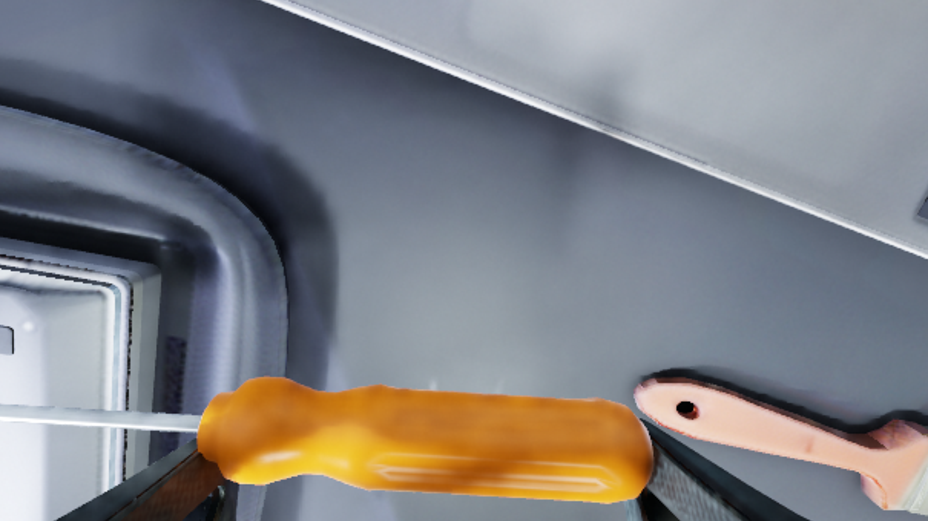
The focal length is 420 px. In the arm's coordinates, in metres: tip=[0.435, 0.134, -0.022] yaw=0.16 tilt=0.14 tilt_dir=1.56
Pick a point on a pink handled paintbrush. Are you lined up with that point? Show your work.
Pink handled paintbrush: pixel (905, 460)
Where the gripper would land: (428, 325)
Gap right in the picture ≈ 0.195 m
Gap up in the picture ≈ -0.058 m
Picture right, in the arm's axes = (cos(yaw), sin(yaw)) = (cos(0.16), sin(0.16)) = (0.987, 0.159)
Picture up, in the arm's axes = (-sin(yaw), cos(yaw)) = (-0.159, 0.987)
Move = gap right * picture right + gap up * picture up = 0.195 * (0.987, 0.159) + (-0.058) * (-0.159, 0.987) = (0.202, -0.026) m
Goal = tip + move = (0.435, 0.134) + (0.202, -0.026) = (0.637, 0.108) m
Distance to move = sqrt(0.202^2 + (-0.026)^2) = 0.204 m
Lined up (within 0.02 m)? 0.204 >= 0.02, so no
